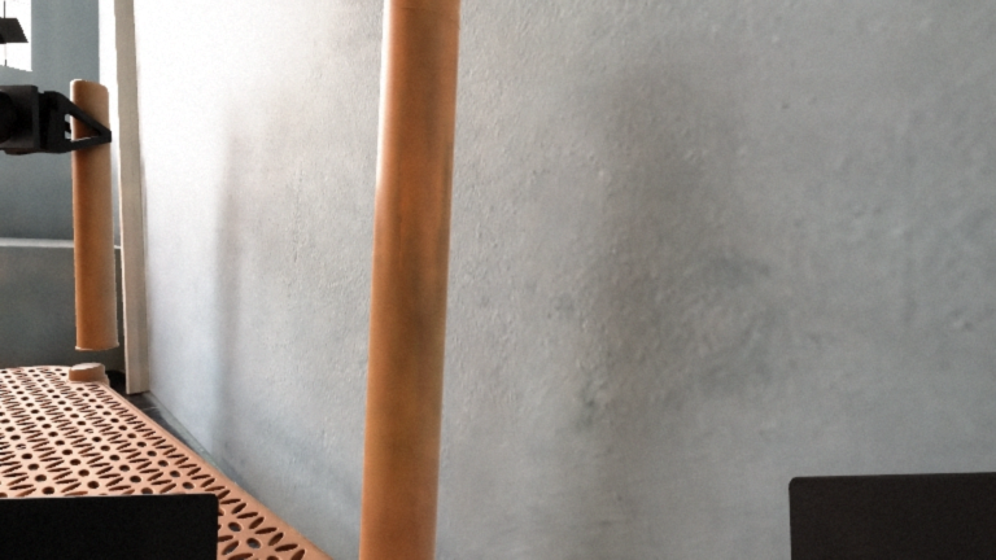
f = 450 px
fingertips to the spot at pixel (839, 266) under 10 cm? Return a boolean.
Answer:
False
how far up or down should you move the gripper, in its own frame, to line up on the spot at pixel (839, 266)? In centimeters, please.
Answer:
5.0 cm up.
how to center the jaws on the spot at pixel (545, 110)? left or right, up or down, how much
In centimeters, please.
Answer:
2.7 cm right / 14.9 cm up.
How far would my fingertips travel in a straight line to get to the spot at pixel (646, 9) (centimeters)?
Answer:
Approx. 24.4 cm.
